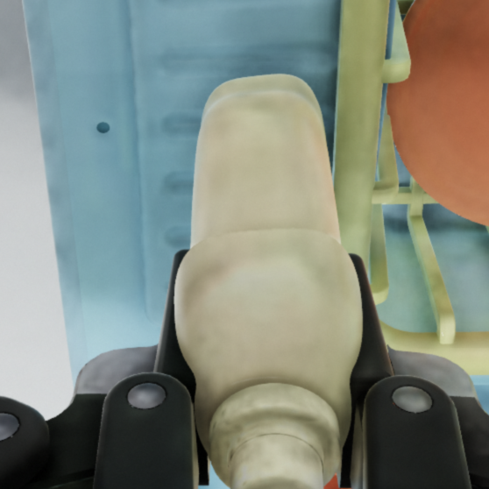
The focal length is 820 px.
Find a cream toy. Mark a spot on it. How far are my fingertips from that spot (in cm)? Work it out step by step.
Where the fingertips would meet: at (268, 293), depth ≈ 15.1 cm
Cream toy: at (297, 352), depth ≈ 10.9 cm
Forward = object depth - fingertip depth = 10.9 - 15.1 = -4.2 cm
Right of the fingertips ≈ 0.3 cm
Down from the fingertips ≈ 0.5 cm
Distance = sqrt(forward^2 + right^2 + down^2) = sqrt((-4.2)^2 + 0.3^2 + 0.5^2) = 4.2 cm
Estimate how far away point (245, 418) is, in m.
0.107
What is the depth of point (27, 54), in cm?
28.9
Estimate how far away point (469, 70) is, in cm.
23.6
